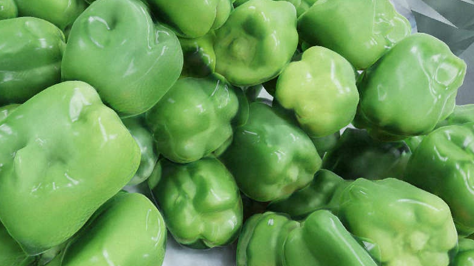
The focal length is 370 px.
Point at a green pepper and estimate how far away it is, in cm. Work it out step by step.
Position in the image: (70, 124)
Edge pixels: (10, 113), (94, 211)
Size in pixels = √((94 - 10)² + (211 - 113)²) = 129 px
Physical size ≈ 8.2 cm
Depth = focal length · physical size / size in pixels = 370 · 8.2 / 129 = 23.5 cm
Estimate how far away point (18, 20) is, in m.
0.29
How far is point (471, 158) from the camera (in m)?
0.29
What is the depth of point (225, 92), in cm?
32.8
